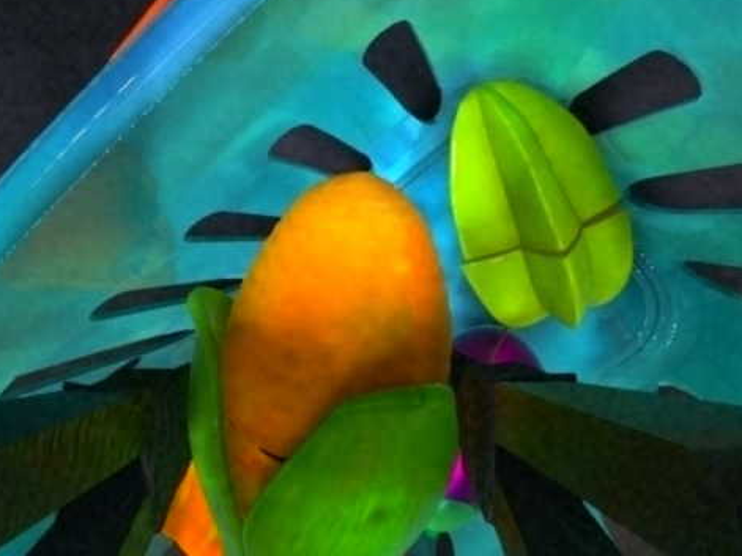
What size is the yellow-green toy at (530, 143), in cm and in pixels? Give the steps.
True size ≈ 4.6 cm
Endpoints: (525, 85), (539, 248)
Apparent size = sqrt((539 - 525)^2 + (248 - 85)^2) = 164 px
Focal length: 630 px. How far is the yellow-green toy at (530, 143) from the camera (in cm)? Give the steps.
Depth = focal length * true size / apparent size = 630 * 4.6 / 164 = 17.7 cm
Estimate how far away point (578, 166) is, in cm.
17.8
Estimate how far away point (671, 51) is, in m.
0.120
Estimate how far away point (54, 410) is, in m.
0.078
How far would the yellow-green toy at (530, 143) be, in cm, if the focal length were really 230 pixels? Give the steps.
Depth = focal length * true size / apparent size = 230 * 4.6 / 164 = 6.5 cm
